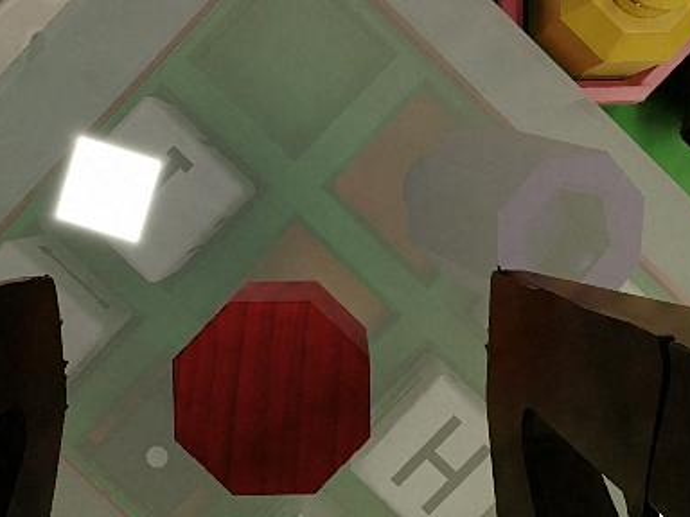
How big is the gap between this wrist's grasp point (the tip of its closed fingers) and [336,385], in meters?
0.009

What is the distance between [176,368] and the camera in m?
0.10

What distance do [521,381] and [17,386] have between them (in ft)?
0.15

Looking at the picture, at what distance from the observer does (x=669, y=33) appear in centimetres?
13.9

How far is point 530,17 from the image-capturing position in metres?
0.17

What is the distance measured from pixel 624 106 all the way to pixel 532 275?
85 millimetres

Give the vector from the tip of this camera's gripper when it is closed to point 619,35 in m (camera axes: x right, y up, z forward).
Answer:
(0.046, 0.040, 0.035)

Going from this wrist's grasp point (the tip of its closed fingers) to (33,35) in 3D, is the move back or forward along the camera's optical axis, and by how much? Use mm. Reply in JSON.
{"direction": "forward", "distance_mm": 71}

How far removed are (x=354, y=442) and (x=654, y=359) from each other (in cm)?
5.0

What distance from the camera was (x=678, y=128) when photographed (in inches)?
6.65

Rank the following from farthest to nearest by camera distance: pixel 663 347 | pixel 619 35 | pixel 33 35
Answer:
pixel 33 35, pixel 619 35, pixel 663 347

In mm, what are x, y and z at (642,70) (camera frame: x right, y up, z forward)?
(48, 30, 159)

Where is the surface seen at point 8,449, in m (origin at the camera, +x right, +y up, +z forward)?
(-0.031, -0.018, 0.092)

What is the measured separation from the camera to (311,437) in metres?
0.10

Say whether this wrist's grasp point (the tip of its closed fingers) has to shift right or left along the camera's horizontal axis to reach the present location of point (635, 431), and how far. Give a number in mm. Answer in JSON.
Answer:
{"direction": "right", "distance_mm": 25}

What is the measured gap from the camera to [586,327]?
69 mm

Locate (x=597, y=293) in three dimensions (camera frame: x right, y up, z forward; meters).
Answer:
(0.020, -0.003, 0.078)

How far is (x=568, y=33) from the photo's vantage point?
0.15 metres

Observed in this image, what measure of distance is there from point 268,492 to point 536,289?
3.7cm

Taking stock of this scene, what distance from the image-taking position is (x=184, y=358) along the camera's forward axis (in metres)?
0.10

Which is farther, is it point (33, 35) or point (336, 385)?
point (33, 35)

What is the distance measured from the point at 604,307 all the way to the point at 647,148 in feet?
0.35

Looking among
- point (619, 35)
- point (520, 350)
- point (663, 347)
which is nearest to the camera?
point (663, 347)

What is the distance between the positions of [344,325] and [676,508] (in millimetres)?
55

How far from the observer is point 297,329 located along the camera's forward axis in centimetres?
9.9

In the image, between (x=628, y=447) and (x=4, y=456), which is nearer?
(x=628, y=447)

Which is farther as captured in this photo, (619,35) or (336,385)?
(619,35)
